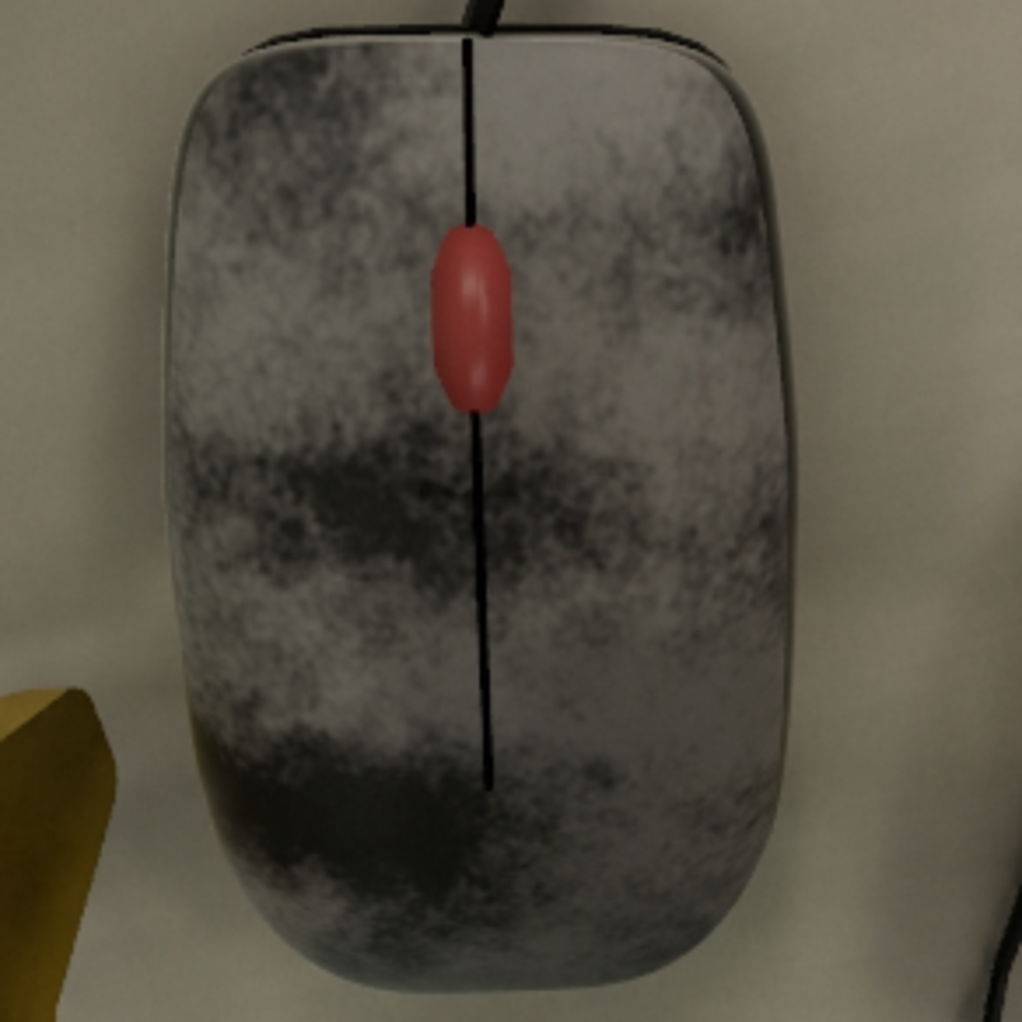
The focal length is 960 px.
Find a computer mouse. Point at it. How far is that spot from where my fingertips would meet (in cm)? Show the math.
Where the fingertips would meet: at (592, 713), depth ≈ 9.4 cm
Computer mouse: at (446, 761), depth ≈ 8.0 cm
Forward = object depth − fingertip depth = 8.0 − 9.4 = -1.4 cm
Right of the fingertips ≈ -1.2 cm
Down from the fingertips ≈ 0.0 cm
Distance = √(forward² + right² + down²) = √((-1.4)² + (-1.2)² + 0.0²) = 1.8 cm
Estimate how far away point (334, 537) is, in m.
0.074
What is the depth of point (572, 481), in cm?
7.4
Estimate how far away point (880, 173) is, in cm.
9.6
